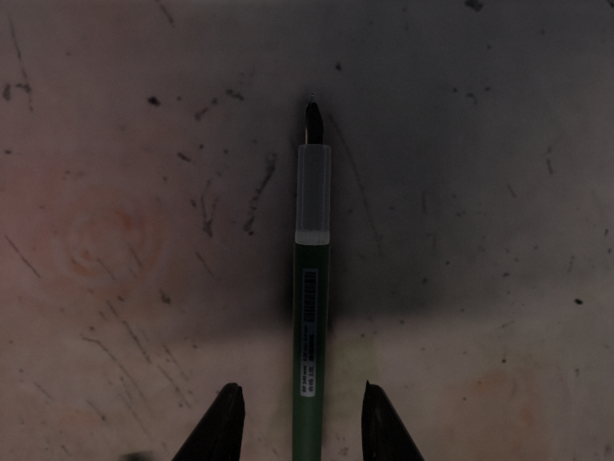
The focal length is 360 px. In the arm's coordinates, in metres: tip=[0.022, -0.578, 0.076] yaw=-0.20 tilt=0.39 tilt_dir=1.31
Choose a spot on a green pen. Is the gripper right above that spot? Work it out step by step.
Green pen: at (304, 401)
Going straight down, the gripper lands at: (305, 368)
Gap right in the image ≈ 0.000 m
Gap up in the image ≈ -0.011 m
Image right, in the arm's axes = (cos(yaw), sin(yaw)) = (cos(-0.20), sin(-0.20)) = (0.980, -0.199)
Image up, in the arm's axes = (-sin(yaw), cos(yaw)) = (0.199, 0.980)
Move = gap right × image right + gap up × image up = 0.000 × (0.980, -0.199) + (-0.011) × (0.199, 0.980) = (-0.002, -0.011) m
Goal = tip + move = (0.022, -0.578) + (-0.002, -0.011) = (0.020, -0.589) m
Length of the move = √((-0.002)² + (-0.011)²) = 0.011 m
Lined up (within 0.02 m)? 0.011 < 0.02, so yes
